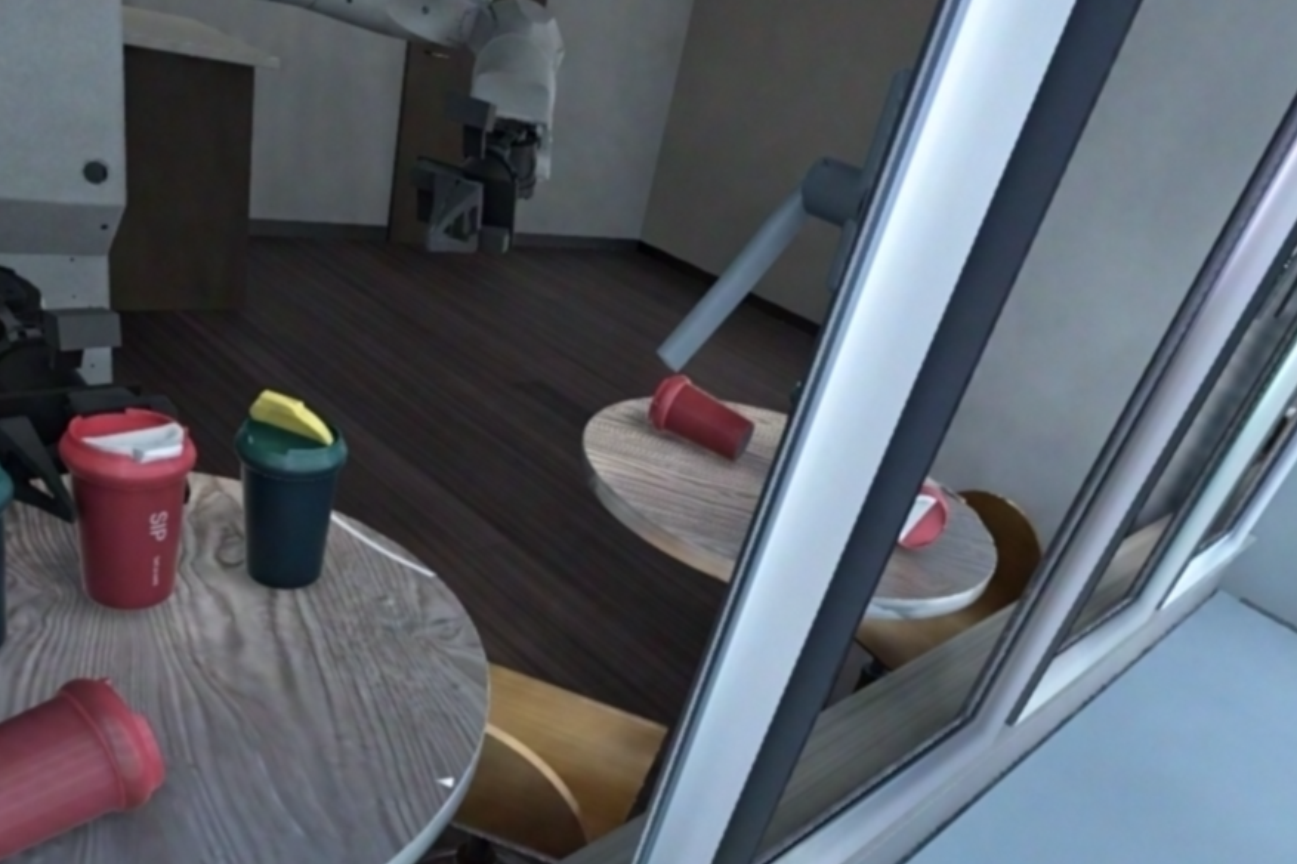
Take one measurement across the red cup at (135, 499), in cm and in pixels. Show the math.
Real span: about 14.8 cm
Endpoints: (121, 414), (154, 606)
Span in pixels = sqrt((154 - 121)^2 + (606 - 414)^2) = 195 px
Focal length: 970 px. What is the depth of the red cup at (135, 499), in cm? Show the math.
Distance from the camera = focal length * real span / span in pixels = 970 * 14.8 / 195 = 73.6 cm
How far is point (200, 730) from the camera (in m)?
0.678
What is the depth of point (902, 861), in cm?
107.8
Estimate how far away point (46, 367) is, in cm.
74.1
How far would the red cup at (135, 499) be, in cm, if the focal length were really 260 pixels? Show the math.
Distance from the camera = focal length * real span / span in pixels = 260 * 14.8 / 195 = 19.7 cm
